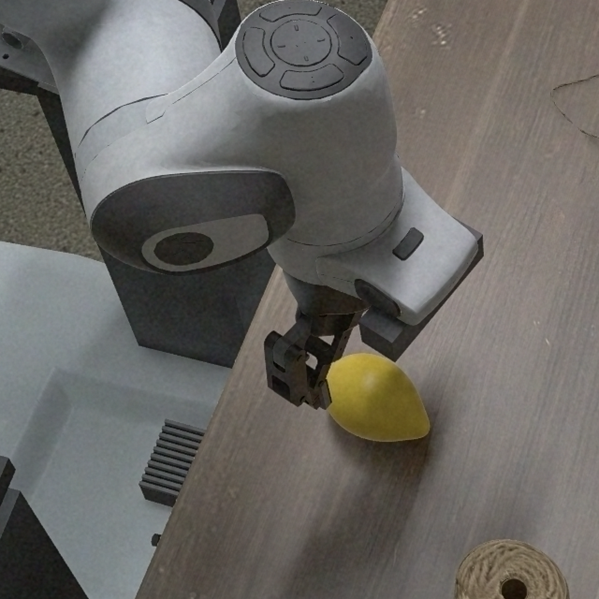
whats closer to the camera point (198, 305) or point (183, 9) Point (183, 9).
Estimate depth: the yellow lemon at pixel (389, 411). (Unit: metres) Approx. 1.21 m.
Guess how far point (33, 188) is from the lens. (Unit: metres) Approx. 2.45 m.
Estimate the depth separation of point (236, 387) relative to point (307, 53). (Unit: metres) Approx. 0.41 m.
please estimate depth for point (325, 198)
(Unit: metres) Approx. 0.92 m.
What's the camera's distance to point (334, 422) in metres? Approx. 1.26 m.
